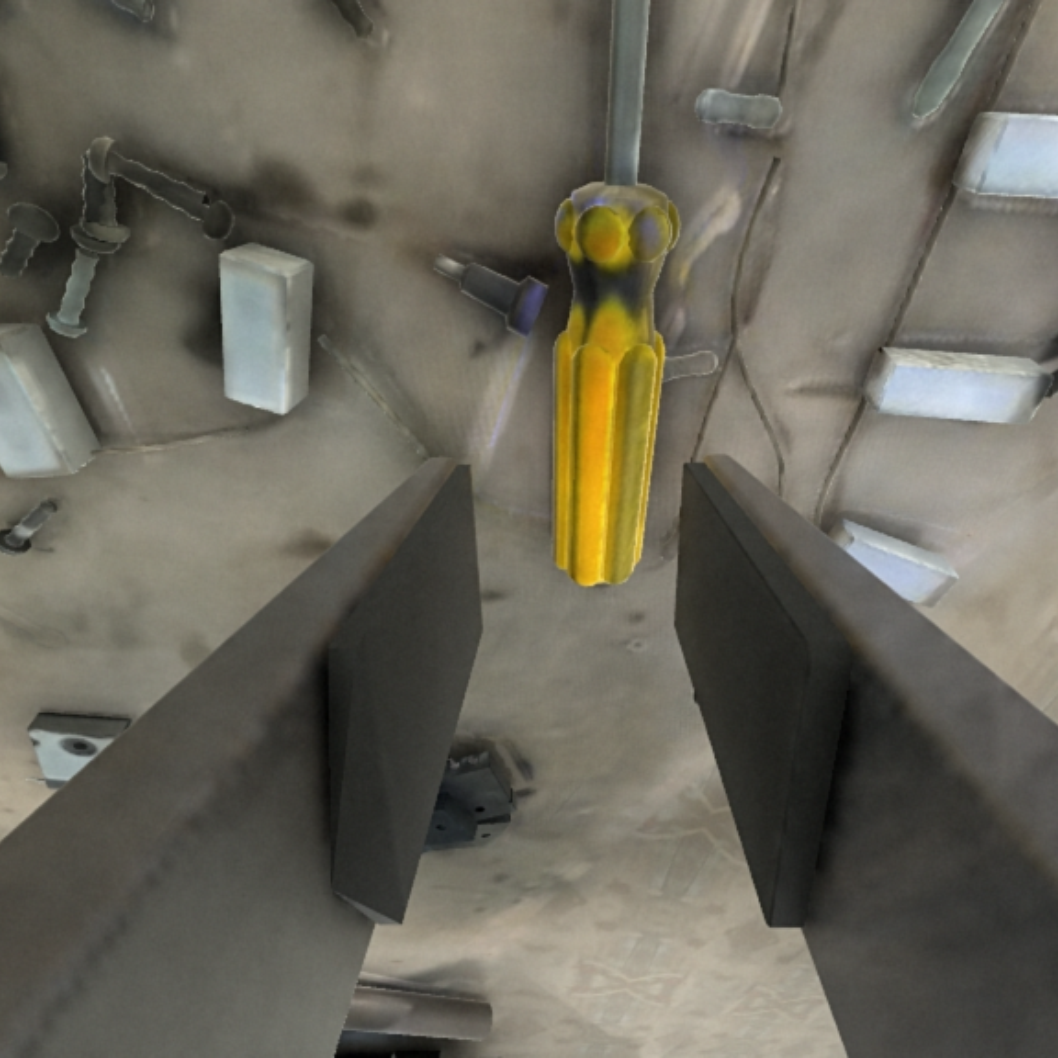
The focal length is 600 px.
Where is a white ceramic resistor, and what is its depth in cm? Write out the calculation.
Location: (22, 370)
Edges: (39, 477), (52, 350)
Span in pixels = sqrt((52 - 39)^2 + (477 - 350)^2) = 128 px
Physical span ≈ 2.1 cm
Depth = focal length * physical span / span in pixels = 600 * 2.1 / 128 = 9.8 cm
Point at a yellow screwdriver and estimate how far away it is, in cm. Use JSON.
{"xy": [614, 346], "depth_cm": 9.2}
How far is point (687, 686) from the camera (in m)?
0.17
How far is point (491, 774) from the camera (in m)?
0.17
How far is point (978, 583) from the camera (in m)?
0.16
